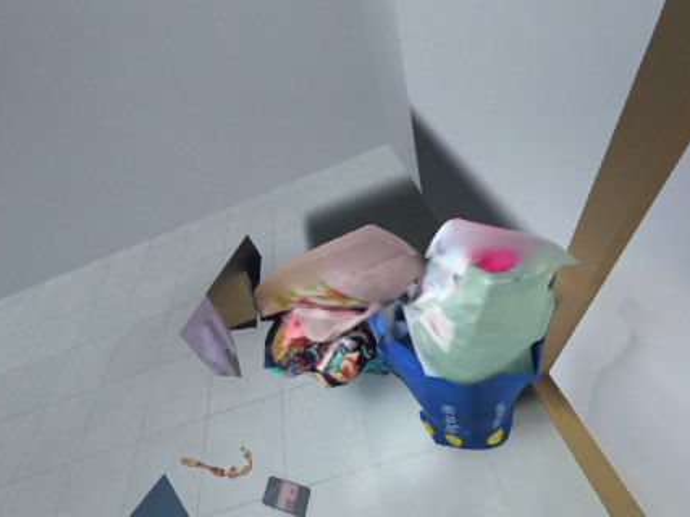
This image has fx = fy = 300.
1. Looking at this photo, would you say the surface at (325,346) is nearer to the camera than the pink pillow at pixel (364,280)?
No.
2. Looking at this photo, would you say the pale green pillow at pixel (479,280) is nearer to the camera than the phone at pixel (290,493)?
Yes.
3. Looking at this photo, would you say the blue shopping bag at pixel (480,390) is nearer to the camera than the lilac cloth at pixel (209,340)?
Yes.
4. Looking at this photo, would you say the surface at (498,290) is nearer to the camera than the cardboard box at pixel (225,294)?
Yes.
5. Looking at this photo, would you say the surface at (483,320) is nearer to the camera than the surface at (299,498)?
Yes.
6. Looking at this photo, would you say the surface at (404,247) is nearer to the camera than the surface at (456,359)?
Yes.
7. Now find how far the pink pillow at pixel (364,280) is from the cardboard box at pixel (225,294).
111.2cm.
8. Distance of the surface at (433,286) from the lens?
58.3cm.
